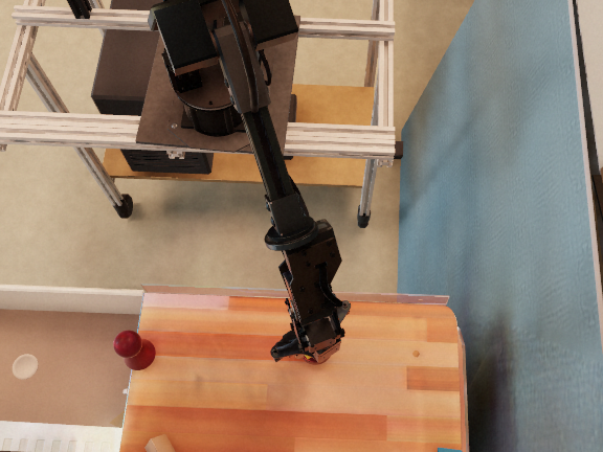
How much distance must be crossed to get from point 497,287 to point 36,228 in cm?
103.5

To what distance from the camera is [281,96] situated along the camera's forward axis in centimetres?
88.4

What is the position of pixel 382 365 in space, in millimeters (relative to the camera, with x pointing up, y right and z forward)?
(-170, 99, 804)

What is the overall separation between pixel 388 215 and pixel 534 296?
0.70 m

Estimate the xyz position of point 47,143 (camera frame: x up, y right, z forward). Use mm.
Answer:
(108, -332, 887)

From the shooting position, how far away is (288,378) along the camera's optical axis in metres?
0.80

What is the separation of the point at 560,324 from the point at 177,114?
0.54 metres

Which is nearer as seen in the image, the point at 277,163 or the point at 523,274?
the point at 277,163

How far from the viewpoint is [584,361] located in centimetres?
65.5

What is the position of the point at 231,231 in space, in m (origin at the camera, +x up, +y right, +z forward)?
(-0.013, -0.152, 1.466)

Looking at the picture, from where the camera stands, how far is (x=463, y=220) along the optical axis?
105.9 cm

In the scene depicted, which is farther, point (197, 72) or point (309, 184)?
point (309, 184)

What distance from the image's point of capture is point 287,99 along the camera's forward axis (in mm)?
882

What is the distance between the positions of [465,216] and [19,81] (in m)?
0.69

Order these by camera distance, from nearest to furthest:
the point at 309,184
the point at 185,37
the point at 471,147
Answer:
the point at 185,37 → the point at 471,147 → the point at 309,184

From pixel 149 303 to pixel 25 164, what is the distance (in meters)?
0.86

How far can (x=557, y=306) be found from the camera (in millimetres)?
724

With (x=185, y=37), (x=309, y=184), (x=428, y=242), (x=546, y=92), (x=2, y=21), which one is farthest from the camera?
(x=2, y=21)

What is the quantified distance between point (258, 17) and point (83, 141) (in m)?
0.44

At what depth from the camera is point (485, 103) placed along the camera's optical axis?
1.03 meters

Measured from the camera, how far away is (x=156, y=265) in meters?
1.44

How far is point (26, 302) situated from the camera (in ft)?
2.98

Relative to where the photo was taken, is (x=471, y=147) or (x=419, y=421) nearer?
(x=419, y=421)
